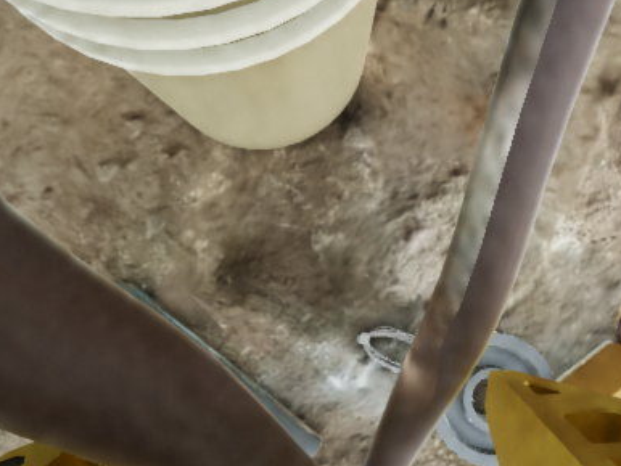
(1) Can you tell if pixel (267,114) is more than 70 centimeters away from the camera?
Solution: No
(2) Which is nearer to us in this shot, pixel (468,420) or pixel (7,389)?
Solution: pixel (7,389)
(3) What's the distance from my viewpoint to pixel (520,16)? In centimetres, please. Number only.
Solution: 5.1
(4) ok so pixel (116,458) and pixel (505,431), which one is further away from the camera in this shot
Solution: pixel (505,431)
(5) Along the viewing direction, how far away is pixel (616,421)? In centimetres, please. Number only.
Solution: 6.4
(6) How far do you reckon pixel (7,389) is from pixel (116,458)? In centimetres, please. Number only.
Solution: 1.6
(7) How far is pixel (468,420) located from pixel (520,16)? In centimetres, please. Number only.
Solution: 39.0
